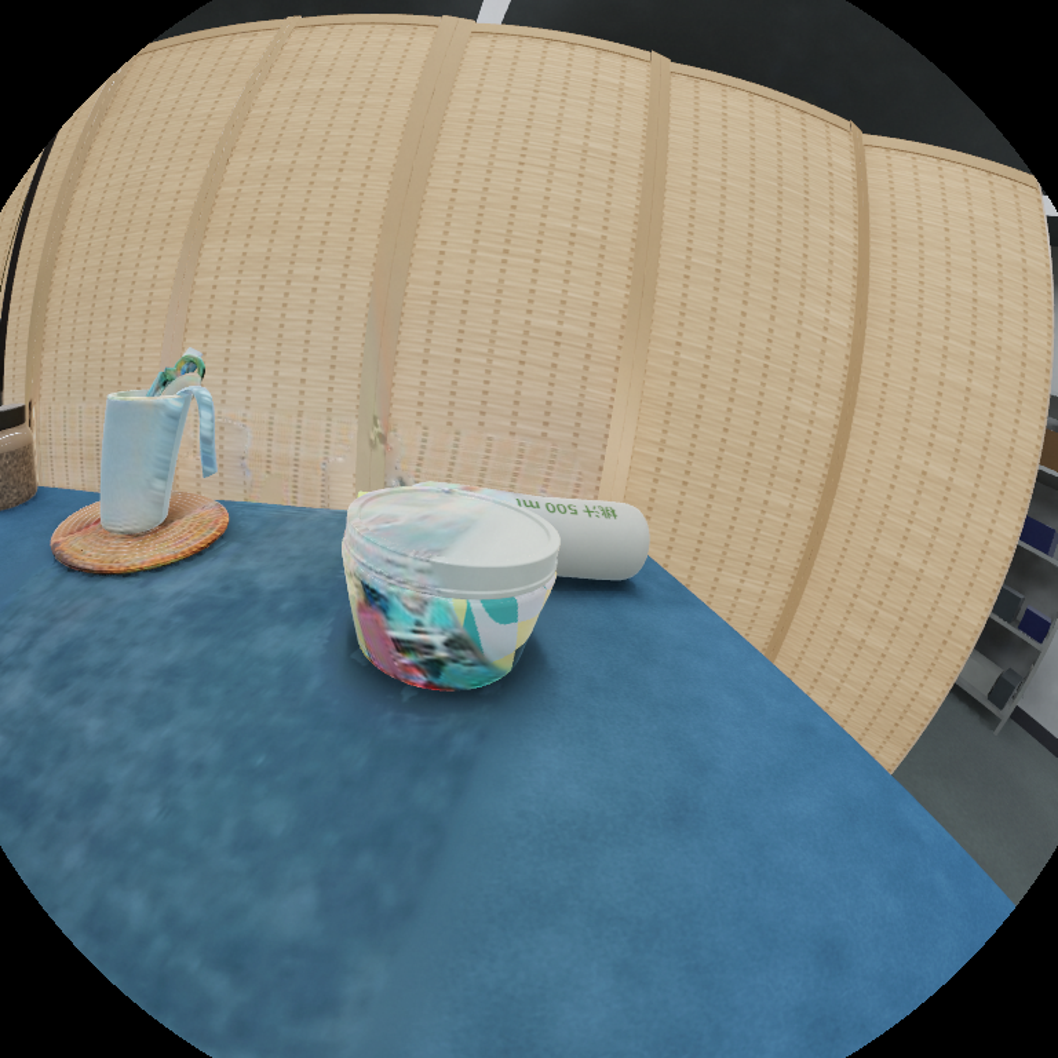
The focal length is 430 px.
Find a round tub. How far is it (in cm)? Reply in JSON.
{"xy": [475, 634], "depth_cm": 17.1}
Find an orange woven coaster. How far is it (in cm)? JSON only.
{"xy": [152, 551], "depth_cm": 20.8}
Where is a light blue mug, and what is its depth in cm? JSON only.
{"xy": [141, 433], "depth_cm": 20.6}
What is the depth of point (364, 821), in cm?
11.2
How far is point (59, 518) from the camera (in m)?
0.205
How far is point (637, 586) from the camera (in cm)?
34.9
